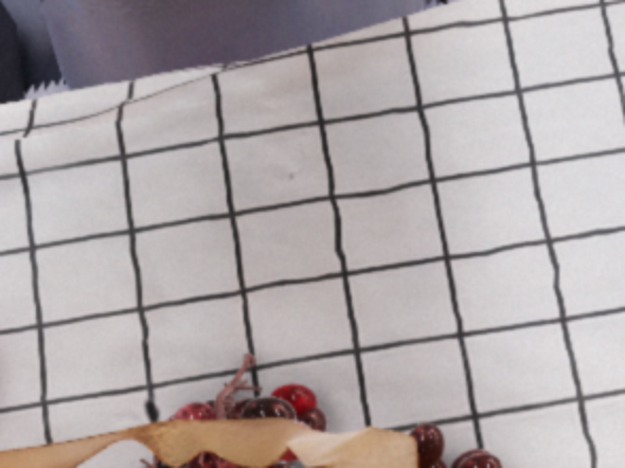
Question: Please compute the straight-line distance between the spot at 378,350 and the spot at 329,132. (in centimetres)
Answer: About 11.0 cm.

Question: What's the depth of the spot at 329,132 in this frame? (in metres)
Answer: About 0.620 m.

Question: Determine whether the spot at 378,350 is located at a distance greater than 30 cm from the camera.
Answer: Yep.

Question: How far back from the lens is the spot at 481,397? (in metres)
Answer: About 0.570 m.

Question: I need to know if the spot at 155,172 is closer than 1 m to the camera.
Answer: Yep.

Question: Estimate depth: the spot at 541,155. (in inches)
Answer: About 23.8 in.

